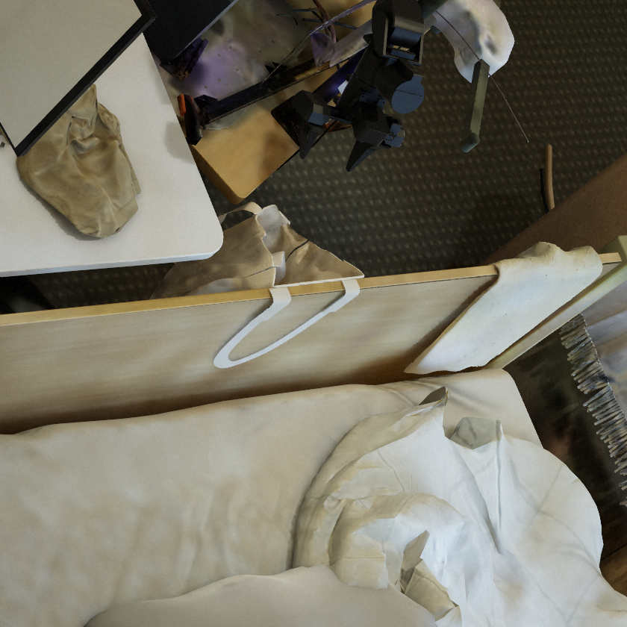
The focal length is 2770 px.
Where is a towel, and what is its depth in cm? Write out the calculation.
Position in the image: (489, 316)
Opposite edges: (411, 373), (574, 247)
Apparent size = √((574 − 411)² + (373 − 247)²) = 206 px
True size ≈ 36.8 cm
Depth = focal length × true size / apparent size = 2770 × 36.8 / 206 = 494.8 cm
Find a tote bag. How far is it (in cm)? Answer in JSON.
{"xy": [242, 249], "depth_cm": 442.3}
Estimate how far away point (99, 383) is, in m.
4.38
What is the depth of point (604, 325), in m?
5.52
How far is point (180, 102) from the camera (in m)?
4.73
